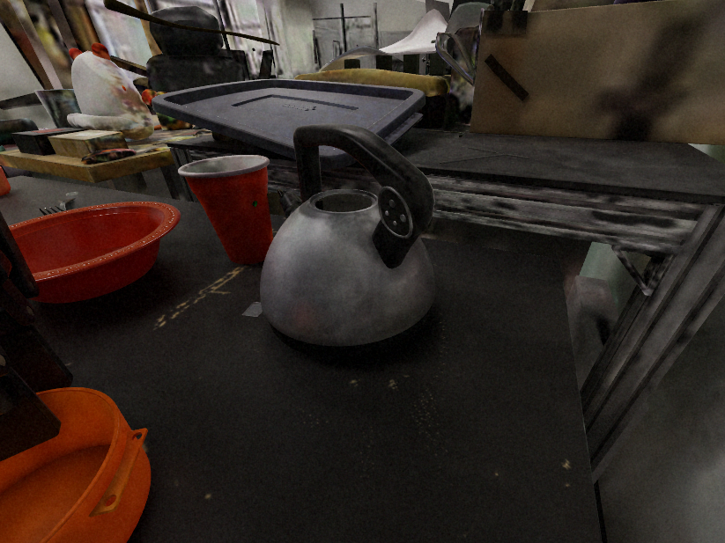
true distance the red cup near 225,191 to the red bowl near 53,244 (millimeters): 213
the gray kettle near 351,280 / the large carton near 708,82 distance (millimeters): 564
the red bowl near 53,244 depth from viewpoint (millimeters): 343
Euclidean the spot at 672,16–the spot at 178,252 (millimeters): 671
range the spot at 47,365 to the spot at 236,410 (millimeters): 95
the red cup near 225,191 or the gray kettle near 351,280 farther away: red cup
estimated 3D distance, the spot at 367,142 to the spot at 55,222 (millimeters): 368
